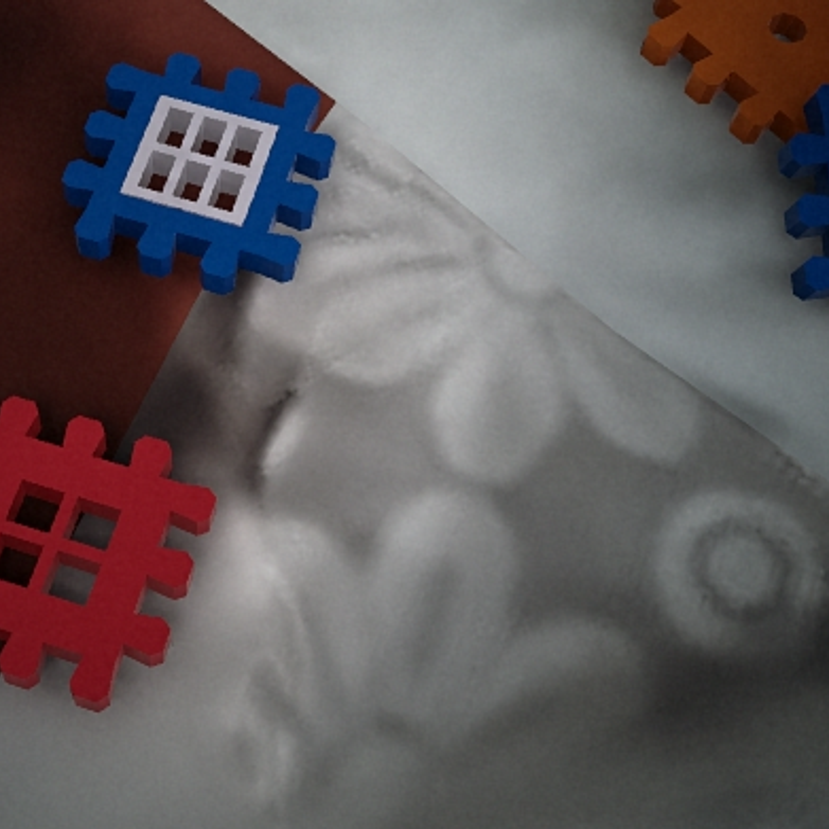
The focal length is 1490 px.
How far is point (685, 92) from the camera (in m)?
0.31
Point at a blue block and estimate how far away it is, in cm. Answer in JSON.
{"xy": [274, 164], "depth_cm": 28.9}
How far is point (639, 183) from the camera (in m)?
0.30
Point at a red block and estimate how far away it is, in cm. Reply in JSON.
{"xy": [79, 641], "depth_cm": 24.6}
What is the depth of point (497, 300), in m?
0.28
